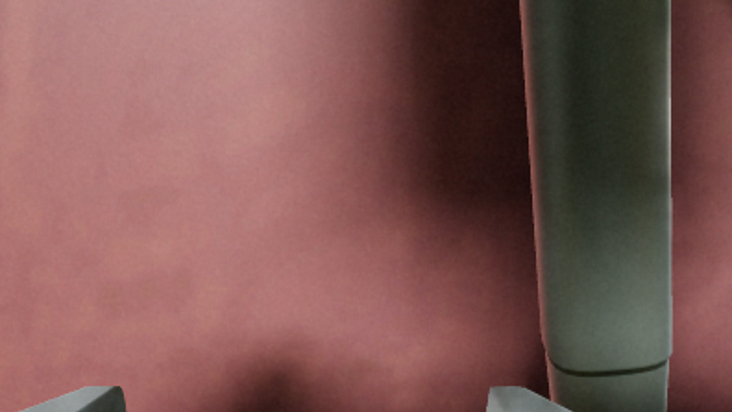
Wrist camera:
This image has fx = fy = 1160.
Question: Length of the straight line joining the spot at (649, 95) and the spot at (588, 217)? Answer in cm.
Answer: 1.5 cm

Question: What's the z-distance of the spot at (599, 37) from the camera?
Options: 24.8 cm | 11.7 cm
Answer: 11.7 cm

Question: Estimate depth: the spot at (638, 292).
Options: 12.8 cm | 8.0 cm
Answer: 12.8 cm

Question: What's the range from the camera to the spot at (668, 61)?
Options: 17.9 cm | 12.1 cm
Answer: 12.1 cm

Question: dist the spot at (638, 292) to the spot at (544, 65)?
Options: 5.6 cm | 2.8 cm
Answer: 2.8 cm

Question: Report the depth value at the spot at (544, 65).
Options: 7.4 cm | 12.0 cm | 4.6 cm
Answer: 12.0 cm

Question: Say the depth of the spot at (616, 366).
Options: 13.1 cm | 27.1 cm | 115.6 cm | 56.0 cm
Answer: 13.1 cm

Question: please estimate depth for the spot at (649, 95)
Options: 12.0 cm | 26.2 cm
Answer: 12.0 cm

